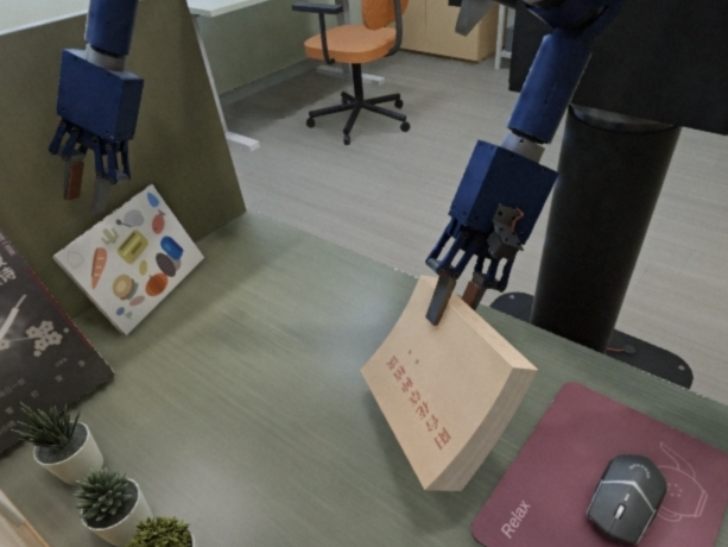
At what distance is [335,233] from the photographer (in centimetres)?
231.1

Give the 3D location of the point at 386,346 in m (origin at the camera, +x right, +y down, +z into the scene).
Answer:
(0.030, 0.092, 0.628)

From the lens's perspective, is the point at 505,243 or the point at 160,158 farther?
the point at 160,158

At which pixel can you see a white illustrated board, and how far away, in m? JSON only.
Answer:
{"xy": [140, 257], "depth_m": 0.855}

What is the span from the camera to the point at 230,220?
1058 millimetres

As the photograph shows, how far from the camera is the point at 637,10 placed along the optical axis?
0.59 meters

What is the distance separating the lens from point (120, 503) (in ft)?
1.68

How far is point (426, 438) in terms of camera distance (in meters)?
0.49

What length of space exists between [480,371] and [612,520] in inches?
8.45

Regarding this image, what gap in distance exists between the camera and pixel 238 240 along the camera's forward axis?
1.00 meters

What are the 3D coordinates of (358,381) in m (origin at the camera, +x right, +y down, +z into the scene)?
(-0.006, 0.151, 0.701)

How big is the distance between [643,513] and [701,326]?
1471 millimetres

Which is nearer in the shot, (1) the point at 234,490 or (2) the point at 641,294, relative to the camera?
(1) the point at 234,490

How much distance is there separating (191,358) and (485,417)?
481mm

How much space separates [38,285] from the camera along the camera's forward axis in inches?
27.52

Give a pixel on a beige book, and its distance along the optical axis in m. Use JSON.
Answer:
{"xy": [437, 383], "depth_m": 0.521}

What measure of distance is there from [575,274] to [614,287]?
0.07 metres

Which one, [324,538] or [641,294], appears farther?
[641,294]

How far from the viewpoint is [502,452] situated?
0.59 metres
